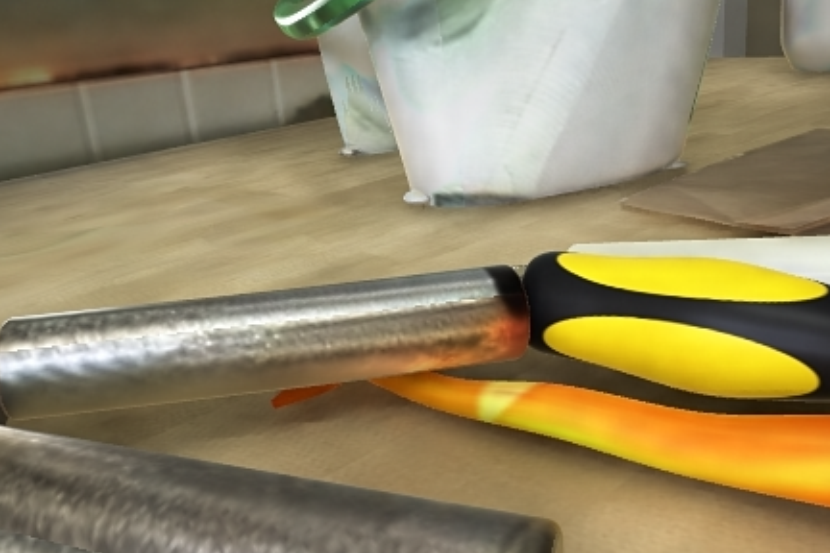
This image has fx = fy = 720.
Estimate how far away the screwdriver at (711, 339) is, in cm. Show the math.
Real size ≈ 2.7 cm
Endpoints: (708, 395), (716, 259)
Size in the image = sqrt((716 - 708)^2 + (395 - 259)^2) = 136 px
Distance from the camera = focal length * real size / size in the image = 720 * 2.7 / 136 = 14.3 cm
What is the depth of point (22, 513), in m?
0.08
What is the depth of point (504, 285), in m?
0.15
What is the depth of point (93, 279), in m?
0.27
